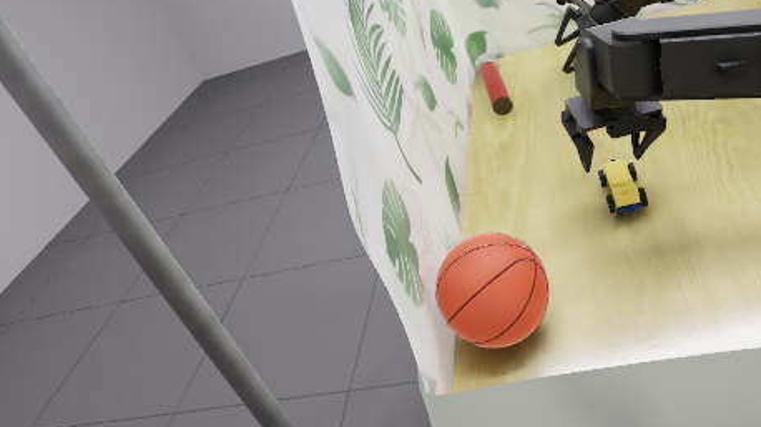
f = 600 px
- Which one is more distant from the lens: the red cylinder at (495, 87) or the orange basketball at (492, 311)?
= red cylinder
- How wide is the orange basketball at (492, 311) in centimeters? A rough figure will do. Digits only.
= 13
